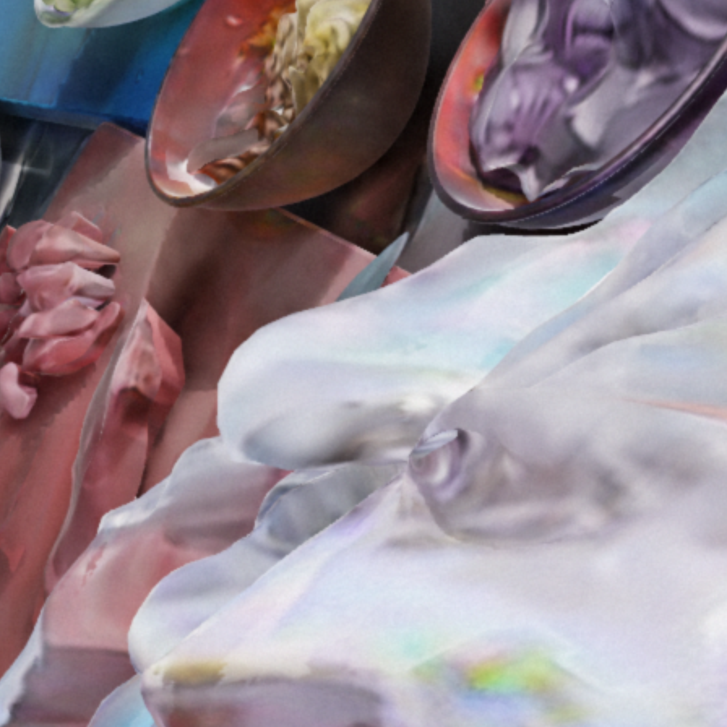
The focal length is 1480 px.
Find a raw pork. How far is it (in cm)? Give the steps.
Position in the image: (65, 317)
Endpoints: (16, 336), (95, 310)
Size in the image = sqrt((95 - 16)^2 + (336 - 310)^2) = 83 px
Real size ≈ 4.1 cm
Distance from the camera = focal length * real size / size in the image = 1480 * 4.1 / 83 = 73.1 cm
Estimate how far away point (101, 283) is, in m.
0.78
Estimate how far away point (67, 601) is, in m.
0.54
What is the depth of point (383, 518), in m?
0.36
